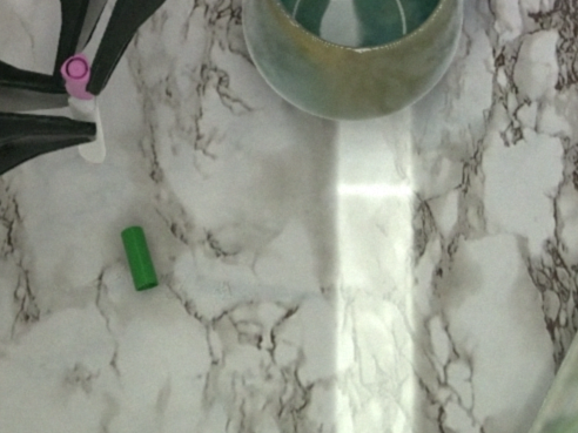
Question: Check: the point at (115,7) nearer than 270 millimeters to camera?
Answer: No.

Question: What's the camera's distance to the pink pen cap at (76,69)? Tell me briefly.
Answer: About 692 millimeters from the camera.

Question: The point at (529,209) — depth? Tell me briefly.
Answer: Close to 870 millimeters.

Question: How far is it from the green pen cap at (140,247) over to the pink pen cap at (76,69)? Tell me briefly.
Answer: Estimated: 172 millimeters.

